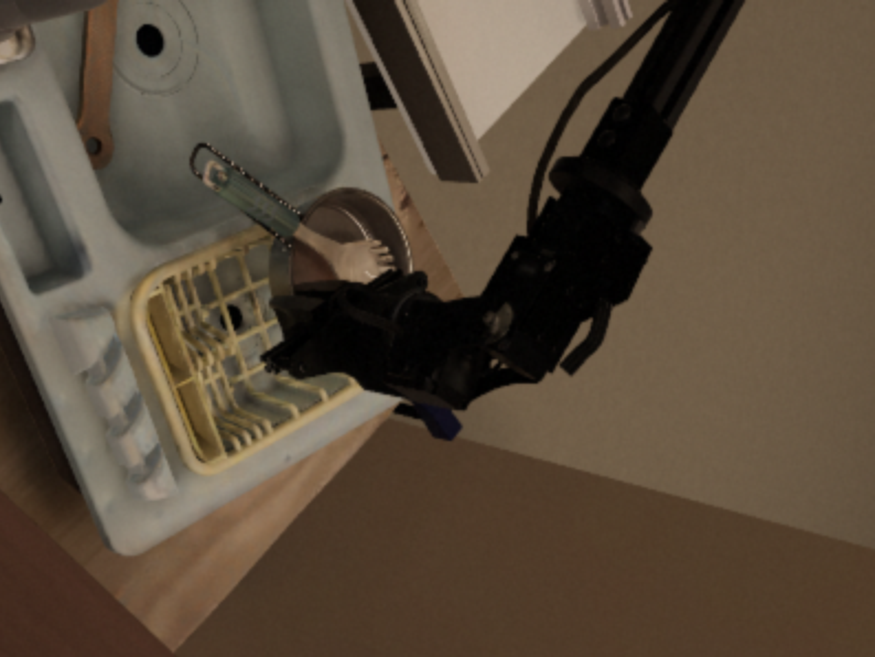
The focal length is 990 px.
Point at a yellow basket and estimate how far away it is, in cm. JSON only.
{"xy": [201, 437], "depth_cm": 63.5}
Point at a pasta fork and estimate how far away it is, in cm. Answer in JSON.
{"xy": [358, 261], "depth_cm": 60.9}
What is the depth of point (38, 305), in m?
0.52
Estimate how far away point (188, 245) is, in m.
0.58
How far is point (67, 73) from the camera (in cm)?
56.6
